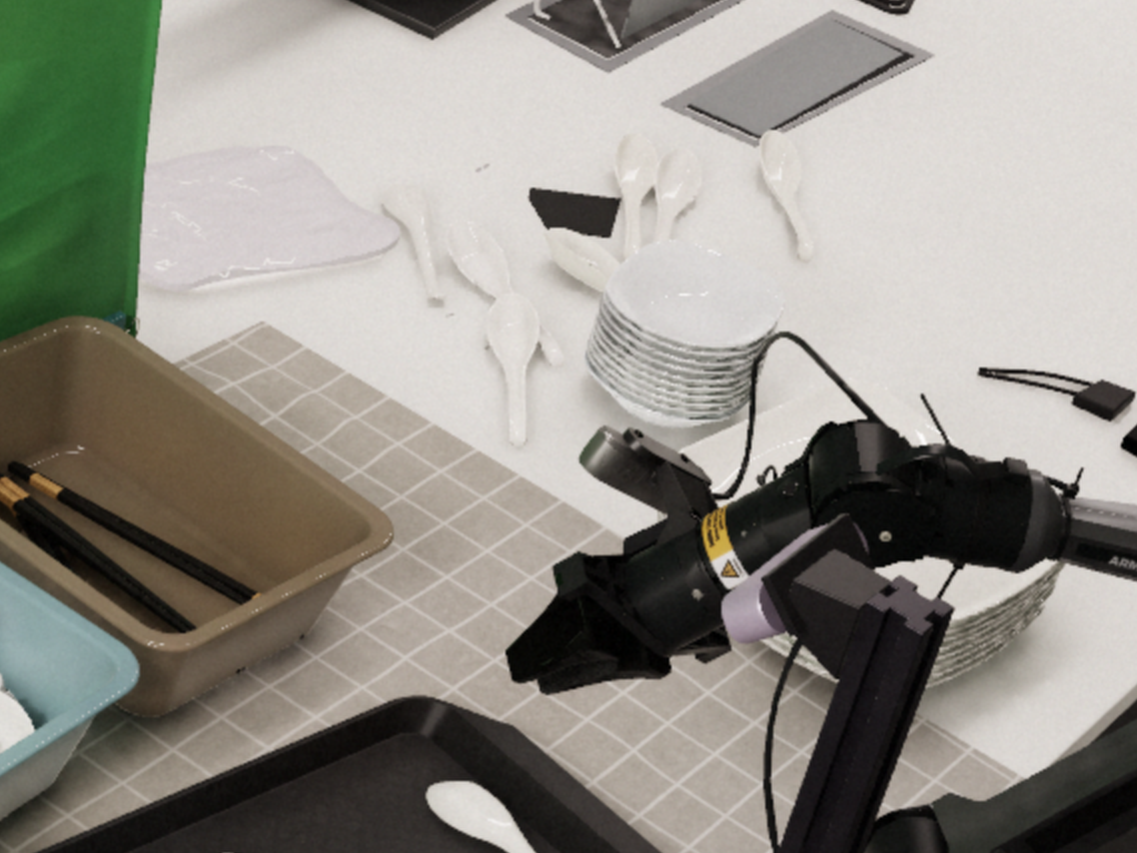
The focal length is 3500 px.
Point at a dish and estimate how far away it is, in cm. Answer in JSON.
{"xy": [752, 302], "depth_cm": 259.7}
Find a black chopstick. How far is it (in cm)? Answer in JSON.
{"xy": [108, 520], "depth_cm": 232.5}
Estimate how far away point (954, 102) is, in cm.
311.3
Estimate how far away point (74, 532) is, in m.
2.298
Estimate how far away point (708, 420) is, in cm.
255.7
